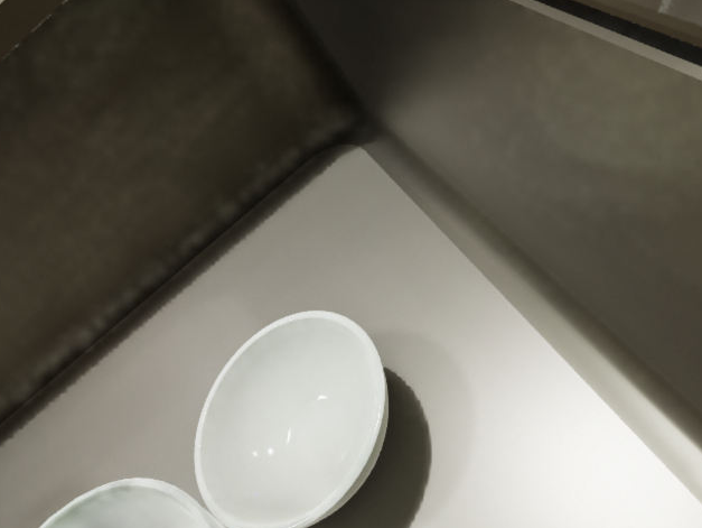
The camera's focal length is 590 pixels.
Looking at this photo, what's the depth of the white bowl @ (319, 436)? Tell me briefly.

It's roughly 30.5 cm from the lens.

the depth at the spot at pixel (438, 341)? Tell me briefly.

30.8 cm or so.

Compare the depth of the spot at pixel (523, 396) and the spot at pixel (240, 419). Which is farther? Tell me briefly.

The spot at pixel (240, 419), I'd say.

Does the gap between the lens and the spot at pixel (683, 130) exceed 13 cm? Reply YES or NO.

NO.

Is the spot at pixel (646, 317) nearer the camera than the spot at pixel (362, 372), or is it the reverse? Tell me briefly.

Going with the spot at pixel (646, 317).

